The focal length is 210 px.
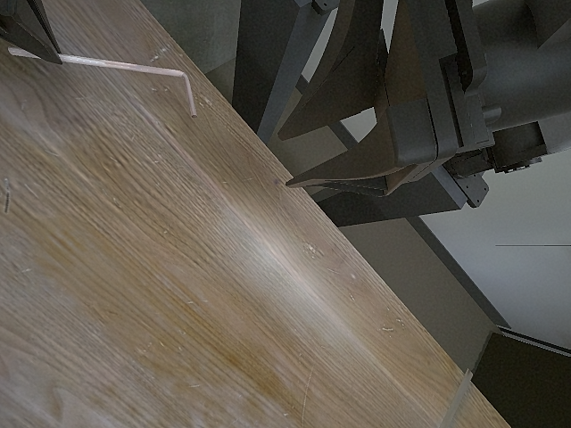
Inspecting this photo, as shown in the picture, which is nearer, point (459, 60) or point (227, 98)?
point (459, 60)

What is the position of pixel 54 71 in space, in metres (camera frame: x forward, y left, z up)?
(0.254, 0.278, 0.171)

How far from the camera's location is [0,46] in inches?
9.49

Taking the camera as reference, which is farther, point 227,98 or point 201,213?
point 227,98

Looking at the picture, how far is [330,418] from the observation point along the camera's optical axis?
0.295 m

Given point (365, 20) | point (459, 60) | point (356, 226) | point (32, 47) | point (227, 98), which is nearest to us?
point (459, 60)

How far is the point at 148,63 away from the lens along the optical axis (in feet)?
0.943

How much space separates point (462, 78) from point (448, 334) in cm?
198.2

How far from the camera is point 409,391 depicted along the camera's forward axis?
339mm

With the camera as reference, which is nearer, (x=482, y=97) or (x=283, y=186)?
(x=482, y=97)

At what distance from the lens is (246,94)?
0.682 m

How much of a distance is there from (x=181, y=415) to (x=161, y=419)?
0.80 inches

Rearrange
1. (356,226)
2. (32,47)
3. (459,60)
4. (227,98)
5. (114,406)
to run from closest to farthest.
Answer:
(459,60) < (32,47) < (114,406) < (227,98) < (356,226)

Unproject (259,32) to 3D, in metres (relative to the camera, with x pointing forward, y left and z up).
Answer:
(0.482, 0.060, 0.416)

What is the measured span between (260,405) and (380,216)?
0.541m

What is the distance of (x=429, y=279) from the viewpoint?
4.890 ft

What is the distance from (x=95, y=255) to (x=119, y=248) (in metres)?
0.023

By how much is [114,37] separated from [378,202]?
2.039 feet

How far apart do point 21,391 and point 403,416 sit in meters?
0.483

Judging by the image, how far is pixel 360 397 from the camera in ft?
1.026

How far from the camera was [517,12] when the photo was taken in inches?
3.09

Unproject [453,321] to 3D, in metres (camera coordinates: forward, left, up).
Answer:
(1.503, -1.201, -0.768)

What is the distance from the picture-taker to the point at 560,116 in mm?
281
